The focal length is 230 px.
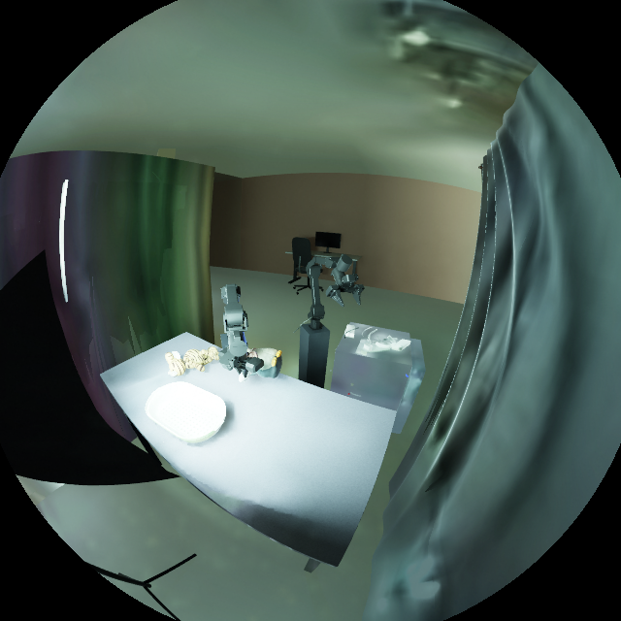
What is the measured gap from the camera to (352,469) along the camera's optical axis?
1.809 feet

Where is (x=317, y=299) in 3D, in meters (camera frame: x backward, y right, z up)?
(-1.366, 0.043, 0.066)

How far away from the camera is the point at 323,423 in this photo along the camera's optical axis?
2.374 ft

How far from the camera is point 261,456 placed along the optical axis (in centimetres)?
57.9

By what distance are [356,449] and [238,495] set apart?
1.226 feet

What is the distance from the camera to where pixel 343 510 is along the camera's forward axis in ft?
1.396

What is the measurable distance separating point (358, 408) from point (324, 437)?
18.8 centimetres

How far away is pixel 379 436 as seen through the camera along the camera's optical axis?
669 millimetres

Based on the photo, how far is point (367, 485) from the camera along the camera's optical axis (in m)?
0.496

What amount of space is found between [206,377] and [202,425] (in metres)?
0.275

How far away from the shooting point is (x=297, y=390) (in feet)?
2.890

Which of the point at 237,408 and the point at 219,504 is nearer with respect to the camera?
the point at 219,504

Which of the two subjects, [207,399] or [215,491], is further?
[207,399]

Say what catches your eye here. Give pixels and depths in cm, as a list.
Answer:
- basket [193, 412]: 69.6 cm
- tiger plush [177, 370]: 83.3 cm

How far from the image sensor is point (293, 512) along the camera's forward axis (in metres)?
0.418

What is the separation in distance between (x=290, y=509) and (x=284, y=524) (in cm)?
4.5

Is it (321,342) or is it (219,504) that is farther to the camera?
(321,342)

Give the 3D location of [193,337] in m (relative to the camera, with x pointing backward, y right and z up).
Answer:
(-1.208, -0.667, -0.152)
